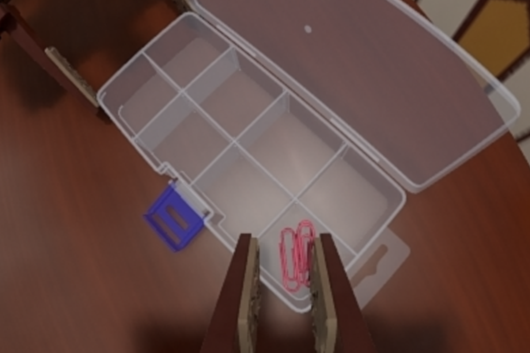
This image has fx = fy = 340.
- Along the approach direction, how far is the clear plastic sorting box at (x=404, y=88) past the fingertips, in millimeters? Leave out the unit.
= 6
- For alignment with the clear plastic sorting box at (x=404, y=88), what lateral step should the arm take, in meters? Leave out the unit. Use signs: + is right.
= 0.036
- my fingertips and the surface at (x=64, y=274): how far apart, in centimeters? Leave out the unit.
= 12.3
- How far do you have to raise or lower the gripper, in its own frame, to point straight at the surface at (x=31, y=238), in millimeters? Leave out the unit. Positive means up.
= -21
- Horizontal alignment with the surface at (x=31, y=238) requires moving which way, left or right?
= left
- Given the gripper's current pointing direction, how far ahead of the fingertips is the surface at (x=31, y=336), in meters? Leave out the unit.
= 0.008
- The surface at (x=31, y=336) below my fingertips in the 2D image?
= yes
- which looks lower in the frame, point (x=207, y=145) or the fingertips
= the fingertips
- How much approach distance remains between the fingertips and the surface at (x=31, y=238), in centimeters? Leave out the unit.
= 3.7
